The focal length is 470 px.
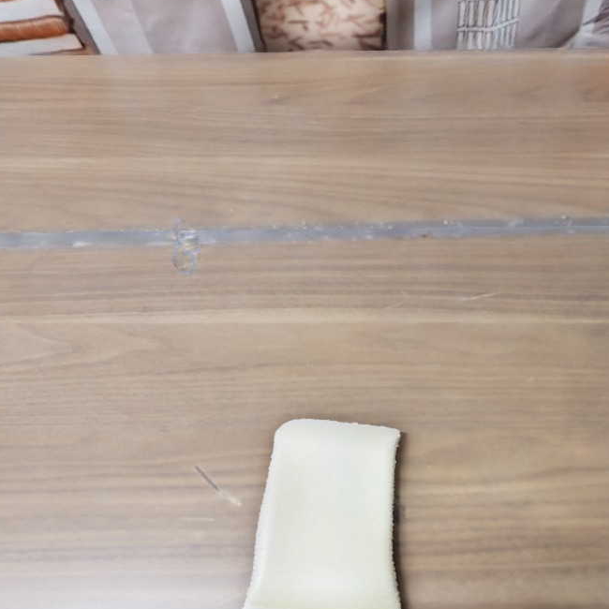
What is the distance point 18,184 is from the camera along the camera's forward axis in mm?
450

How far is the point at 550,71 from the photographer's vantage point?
482mm

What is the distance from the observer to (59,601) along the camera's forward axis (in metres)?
0.255

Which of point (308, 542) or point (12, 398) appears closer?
point (308, 542)

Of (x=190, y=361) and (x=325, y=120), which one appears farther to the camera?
(x=325, y=120)

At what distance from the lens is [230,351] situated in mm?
332

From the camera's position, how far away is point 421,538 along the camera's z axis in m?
0.250

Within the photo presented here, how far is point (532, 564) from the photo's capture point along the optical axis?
9.28 inches

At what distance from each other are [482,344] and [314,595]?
0.624 feet

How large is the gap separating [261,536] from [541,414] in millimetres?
186

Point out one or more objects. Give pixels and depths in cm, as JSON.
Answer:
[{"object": "cream sponge", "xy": [321, 509], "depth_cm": 25.1}]

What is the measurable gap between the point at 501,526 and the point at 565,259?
209mm

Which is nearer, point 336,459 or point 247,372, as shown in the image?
point 336,459

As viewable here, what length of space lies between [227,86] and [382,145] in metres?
0.183

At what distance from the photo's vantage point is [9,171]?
460 mm

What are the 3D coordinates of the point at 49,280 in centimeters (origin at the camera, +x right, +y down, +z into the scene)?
(-19.3, -1.6, 38.3)

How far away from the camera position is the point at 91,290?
374mm

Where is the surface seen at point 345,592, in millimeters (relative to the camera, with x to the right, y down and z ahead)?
(21, 147, 227)
